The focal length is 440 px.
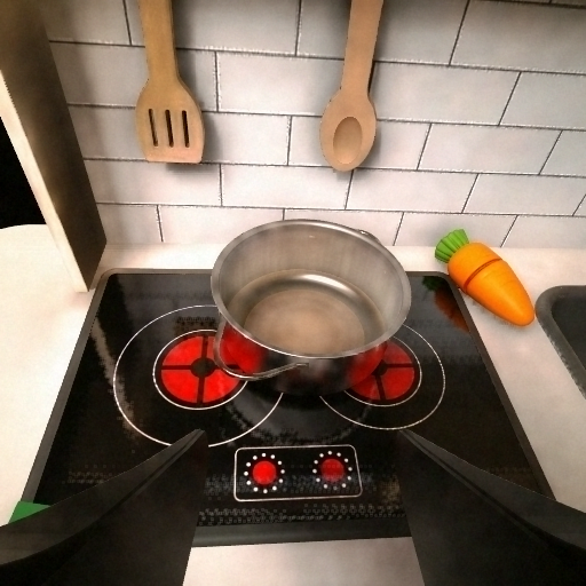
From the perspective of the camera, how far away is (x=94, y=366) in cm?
27.5

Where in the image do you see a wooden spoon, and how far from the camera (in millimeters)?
[357,128], 286 millimeters

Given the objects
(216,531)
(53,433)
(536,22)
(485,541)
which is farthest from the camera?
(536,22)

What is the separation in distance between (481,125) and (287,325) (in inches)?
7.77

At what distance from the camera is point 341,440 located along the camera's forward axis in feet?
0.829

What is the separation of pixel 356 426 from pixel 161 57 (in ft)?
0.781

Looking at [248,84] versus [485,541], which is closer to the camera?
[485,541]

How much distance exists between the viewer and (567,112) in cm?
31.1

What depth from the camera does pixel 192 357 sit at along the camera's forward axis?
0.286 metres

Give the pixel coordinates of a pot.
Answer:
(331, 285)

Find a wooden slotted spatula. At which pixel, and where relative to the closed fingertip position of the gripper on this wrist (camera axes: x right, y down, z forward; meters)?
(176, 97), offset (-0.072, -0.159, 0.138)

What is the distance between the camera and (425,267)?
0.371 metres

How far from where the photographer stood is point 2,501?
0.722 ft

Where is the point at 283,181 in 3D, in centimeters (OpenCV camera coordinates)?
(-0.7, -8.5, 33.6)

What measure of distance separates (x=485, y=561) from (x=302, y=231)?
10.21 inches

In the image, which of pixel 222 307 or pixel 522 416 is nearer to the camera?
pixel 222 307

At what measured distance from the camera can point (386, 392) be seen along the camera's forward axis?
277 millimetres

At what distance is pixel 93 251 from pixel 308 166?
0.174 metres

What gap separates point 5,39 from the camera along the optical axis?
0.702 ft

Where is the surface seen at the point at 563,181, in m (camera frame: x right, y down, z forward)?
(0.215, -0.089, 0.351)

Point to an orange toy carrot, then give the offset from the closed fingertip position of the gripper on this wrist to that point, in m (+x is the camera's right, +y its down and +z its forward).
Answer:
(509, 306), offset (0.150, -0.033, 0.185)
